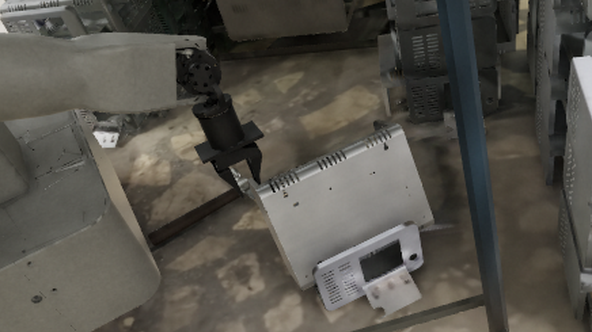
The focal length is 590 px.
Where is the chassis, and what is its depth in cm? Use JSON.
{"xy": [429, 72], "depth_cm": 119.5}
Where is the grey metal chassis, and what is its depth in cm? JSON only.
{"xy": [307, 239], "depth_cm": 93.7}
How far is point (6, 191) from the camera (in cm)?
93.5
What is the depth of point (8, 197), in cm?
94.2
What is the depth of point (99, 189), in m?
0.915
